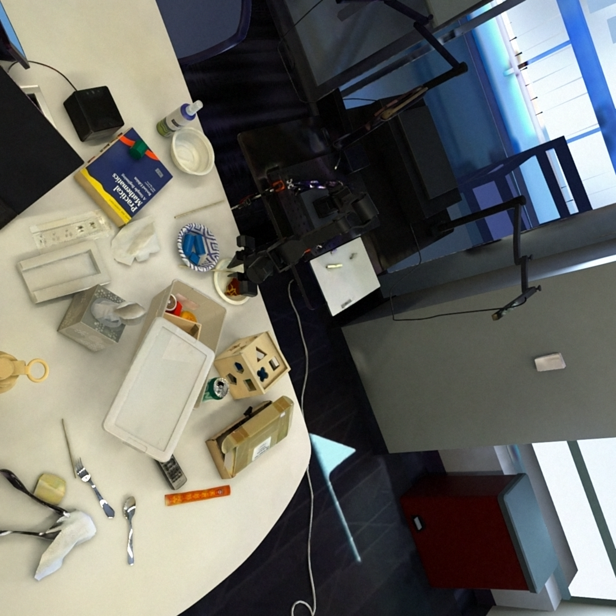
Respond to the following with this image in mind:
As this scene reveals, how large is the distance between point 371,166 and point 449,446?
1.45 meters

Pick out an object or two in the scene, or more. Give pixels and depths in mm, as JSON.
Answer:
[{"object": "blue textbook", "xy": [119, 185], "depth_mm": 1901}, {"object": "black box", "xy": [93, 103], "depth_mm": 1869}, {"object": "white bin lid", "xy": [173, 376], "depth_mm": 1807}, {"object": "yellow water bottle", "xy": [13, 366], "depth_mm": 1383}, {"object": "white bowl", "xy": [192, 145], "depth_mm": 2160}, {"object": "tissue box", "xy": [81, 314], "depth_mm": 1667}]

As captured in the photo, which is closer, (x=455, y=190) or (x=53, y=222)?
(x=53, y=222)

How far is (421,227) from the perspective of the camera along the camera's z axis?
274.7cm

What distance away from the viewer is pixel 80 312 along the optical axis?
1.68 metres

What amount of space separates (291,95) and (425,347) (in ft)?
5.20

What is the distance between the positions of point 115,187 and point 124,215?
0.264 feet

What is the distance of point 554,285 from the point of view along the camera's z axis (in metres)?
2.71

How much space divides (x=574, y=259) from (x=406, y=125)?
3.045 feet

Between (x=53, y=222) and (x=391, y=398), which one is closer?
(x=53, y=222)

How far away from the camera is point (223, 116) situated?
3352mm

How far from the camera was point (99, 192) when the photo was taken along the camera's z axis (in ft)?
6.08

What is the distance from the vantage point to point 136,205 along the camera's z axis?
1.93 metres

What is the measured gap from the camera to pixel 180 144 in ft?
7.01

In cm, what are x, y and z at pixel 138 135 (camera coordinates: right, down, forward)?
(-48.9, -49.6, 198.2)

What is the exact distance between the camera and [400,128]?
261.6cm

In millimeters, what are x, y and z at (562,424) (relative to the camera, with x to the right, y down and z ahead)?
(1063, 486, 2874)

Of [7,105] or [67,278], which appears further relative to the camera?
[67,278]
